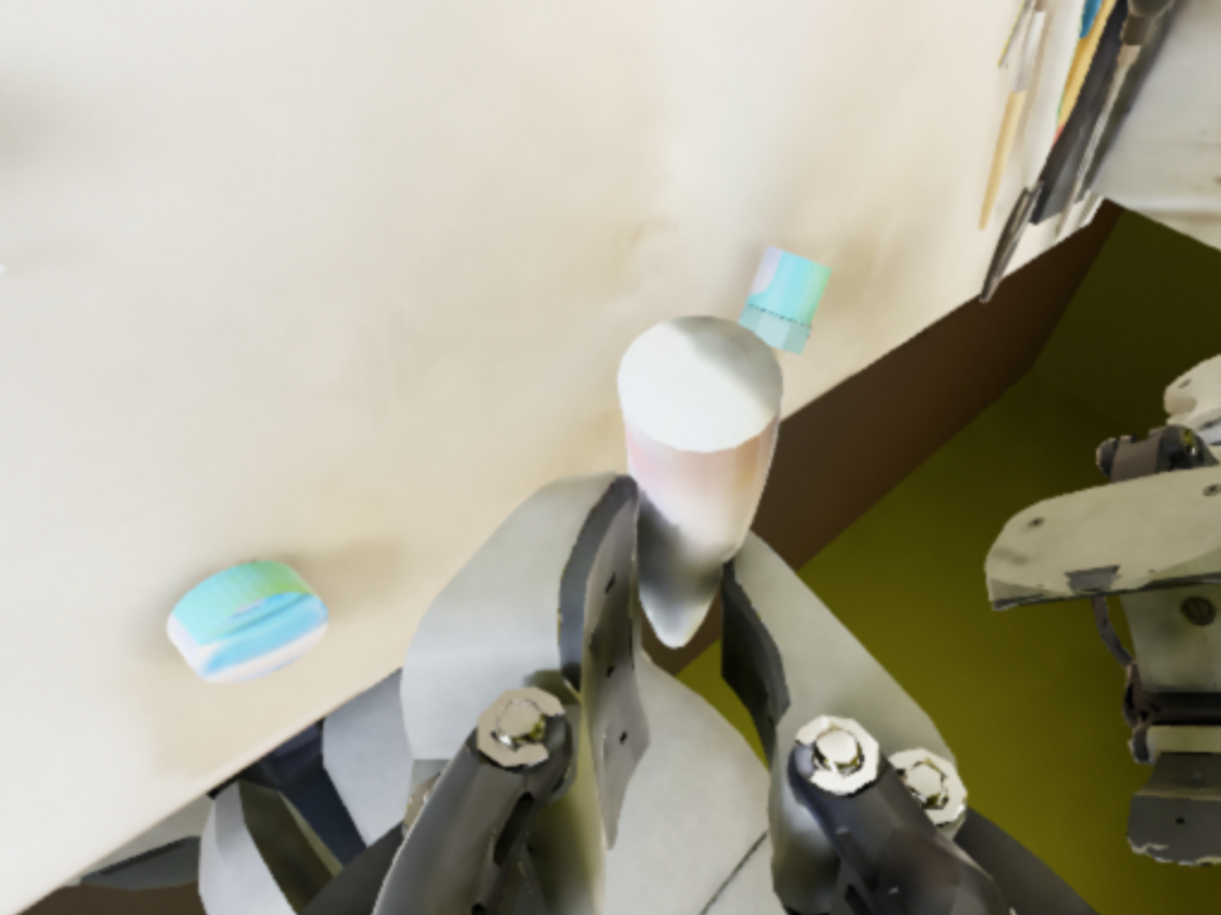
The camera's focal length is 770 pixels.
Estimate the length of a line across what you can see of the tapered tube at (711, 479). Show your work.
True size ≈ 1.6 cm
Endpoints: (632, 479), (765, 479)
Size in pixels = 765 - 632 = 133 px
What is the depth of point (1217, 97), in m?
0.43
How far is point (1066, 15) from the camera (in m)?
0.33
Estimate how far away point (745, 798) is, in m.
0.38
